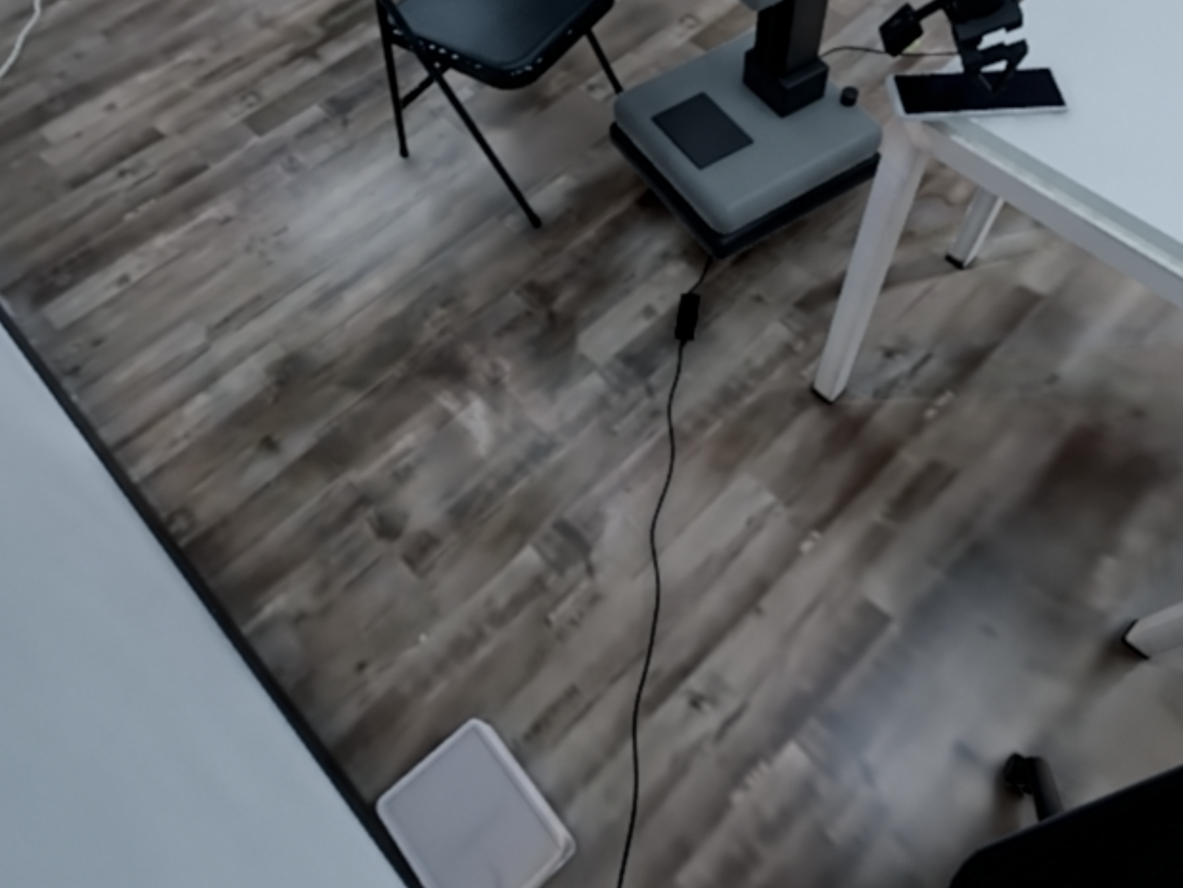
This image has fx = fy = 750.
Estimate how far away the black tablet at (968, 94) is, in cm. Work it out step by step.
Real size: about 21.7 cm
Edge pixels: (891, 98), (1066, 89)
Size in the image = sqrt((1066 - 891)^2 + (98 - 89)^2) = 175 px
Depth = focal length * real size / size in the image = 750 * 21.7 / 175 = 93.0 cm
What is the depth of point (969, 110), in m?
0.927
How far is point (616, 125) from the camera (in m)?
1.842
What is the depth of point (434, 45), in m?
1.569
